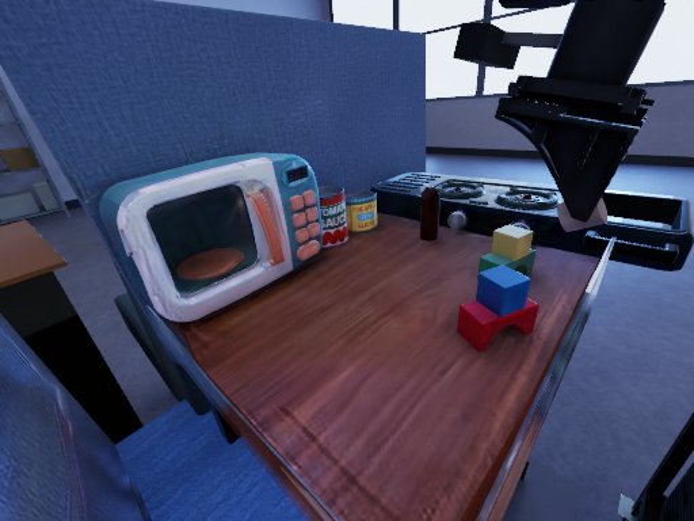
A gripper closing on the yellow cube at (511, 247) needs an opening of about 0.041 metres.
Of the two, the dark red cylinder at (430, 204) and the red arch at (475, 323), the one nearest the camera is the red arch.
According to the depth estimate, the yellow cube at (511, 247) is 0.343 metres from the camera.
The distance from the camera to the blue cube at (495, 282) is 0.259 metres.
